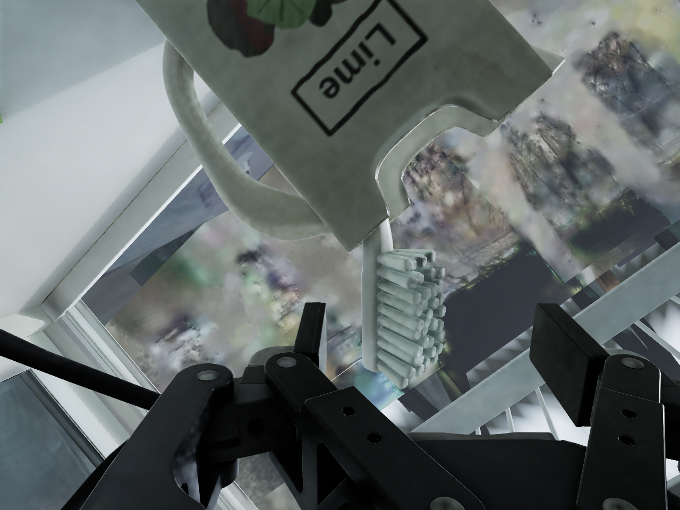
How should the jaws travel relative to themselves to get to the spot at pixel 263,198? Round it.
7 cm left / 3 cm up / 10 cm forward
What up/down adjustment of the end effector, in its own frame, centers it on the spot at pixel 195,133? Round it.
6 cm up
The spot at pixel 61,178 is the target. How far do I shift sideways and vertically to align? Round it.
23 cm left / 3 cm up
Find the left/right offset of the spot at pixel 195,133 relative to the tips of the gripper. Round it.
11 cm left
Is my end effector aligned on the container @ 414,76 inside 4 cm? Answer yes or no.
no
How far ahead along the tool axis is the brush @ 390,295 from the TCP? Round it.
6 cm
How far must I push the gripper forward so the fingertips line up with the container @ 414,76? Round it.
6 cm
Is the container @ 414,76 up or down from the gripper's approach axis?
up
